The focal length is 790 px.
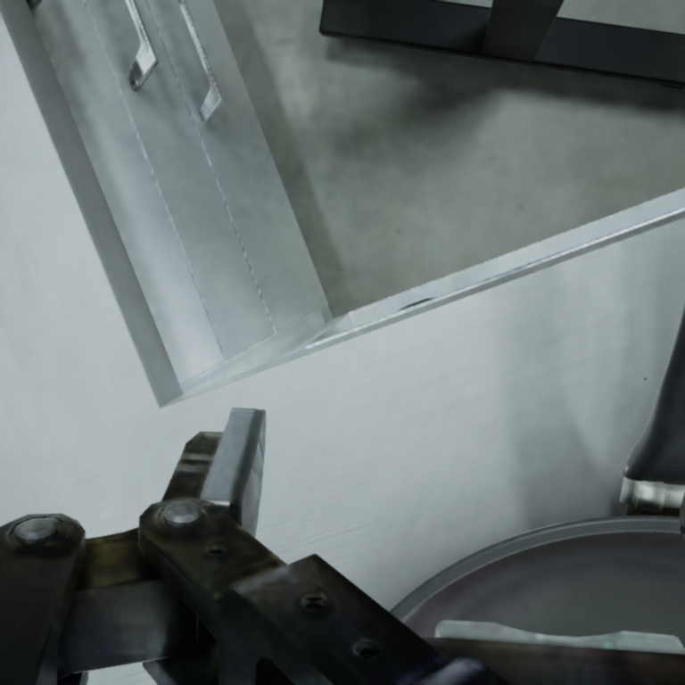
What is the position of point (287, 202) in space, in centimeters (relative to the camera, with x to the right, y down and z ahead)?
(-8.3, -21.2, 119.3)

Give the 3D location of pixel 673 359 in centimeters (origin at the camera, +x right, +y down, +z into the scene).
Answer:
(13.2, 0.7, 31.4)

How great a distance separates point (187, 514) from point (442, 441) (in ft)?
0.995

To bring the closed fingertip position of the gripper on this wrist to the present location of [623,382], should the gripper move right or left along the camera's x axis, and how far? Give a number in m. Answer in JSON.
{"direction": "right", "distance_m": 0.111}

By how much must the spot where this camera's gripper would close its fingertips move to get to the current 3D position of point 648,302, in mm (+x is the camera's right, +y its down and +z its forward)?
(121, -40, 209)

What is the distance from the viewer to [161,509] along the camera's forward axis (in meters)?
0.112

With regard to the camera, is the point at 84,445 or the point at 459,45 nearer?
the point at 84,445

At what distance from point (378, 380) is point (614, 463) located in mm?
124

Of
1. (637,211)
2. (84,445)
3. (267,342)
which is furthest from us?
(637,211)

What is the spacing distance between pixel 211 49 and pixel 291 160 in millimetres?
292

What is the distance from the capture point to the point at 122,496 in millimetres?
428

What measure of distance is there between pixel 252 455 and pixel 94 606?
0.037 m

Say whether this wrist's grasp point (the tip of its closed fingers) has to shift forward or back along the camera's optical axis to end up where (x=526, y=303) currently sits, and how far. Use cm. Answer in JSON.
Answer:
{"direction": "forward", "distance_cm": 21.6}

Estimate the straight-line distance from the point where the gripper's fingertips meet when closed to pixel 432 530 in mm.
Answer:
250

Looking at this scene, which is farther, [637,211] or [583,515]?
[637,211]

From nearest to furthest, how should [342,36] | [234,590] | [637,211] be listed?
1. [234,590]
2. [637,211]
3. [342,36]

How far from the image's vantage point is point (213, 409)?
41.5cm

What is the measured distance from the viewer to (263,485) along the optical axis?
16.42 inches

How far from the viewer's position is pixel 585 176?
4.125 feet

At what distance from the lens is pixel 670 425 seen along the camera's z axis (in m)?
0.319

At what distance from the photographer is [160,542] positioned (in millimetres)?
105

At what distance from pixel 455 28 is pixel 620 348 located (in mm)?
929

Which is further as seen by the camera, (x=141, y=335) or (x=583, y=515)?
(x=141, y=335)

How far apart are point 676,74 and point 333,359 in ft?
3.223

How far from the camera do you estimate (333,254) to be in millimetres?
1325

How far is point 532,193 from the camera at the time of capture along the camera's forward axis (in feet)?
4.170

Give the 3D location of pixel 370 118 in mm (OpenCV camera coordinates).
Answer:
(46, -367, 1288)
